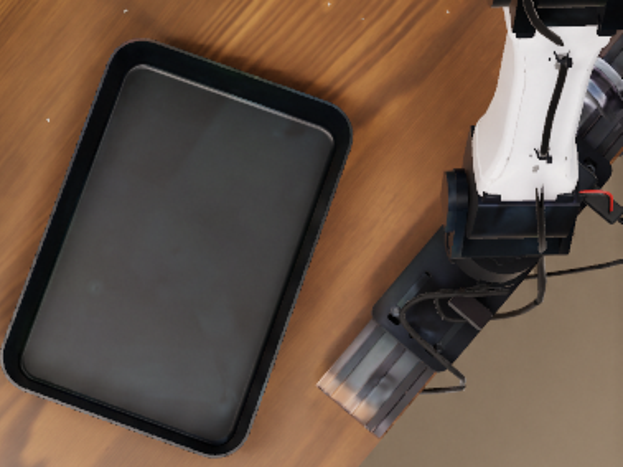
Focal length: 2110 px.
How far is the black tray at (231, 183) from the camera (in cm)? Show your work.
Real size ≈ 27.3 cm
Edge pixels: (113, 423), (241, 71)
Size in pixels = √((241 − 113)² + (423 − 71)²) = 375 px
Depth = focal length × real size ÷ size in pixels = 2110 × 27.3 ÷ 375 = 153.6 cm
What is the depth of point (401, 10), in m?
1.57
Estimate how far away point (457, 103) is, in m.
1.57
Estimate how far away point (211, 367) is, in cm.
153.8
